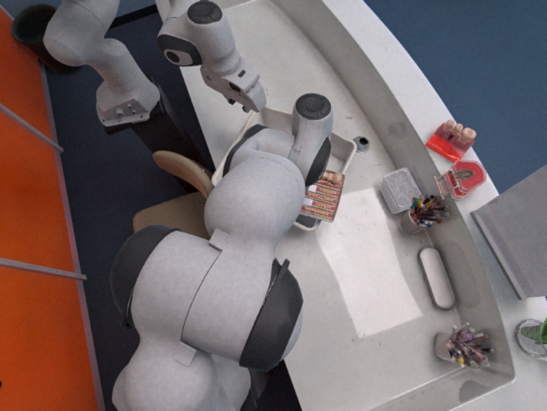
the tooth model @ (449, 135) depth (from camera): 81.2 cm
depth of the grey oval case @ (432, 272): 93.8 cm
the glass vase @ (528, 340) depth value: 66.8 cm
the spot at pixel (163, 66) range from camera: 219.4 cm
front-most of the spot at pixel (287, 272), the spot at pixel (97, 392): the spot at pixel (287, 272)
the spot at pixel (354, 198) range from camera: 104.3 cm
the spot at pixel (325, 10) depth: 105.6 cm
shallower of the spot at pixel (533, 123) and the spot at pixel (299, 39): the spot at pixel (299, 39)
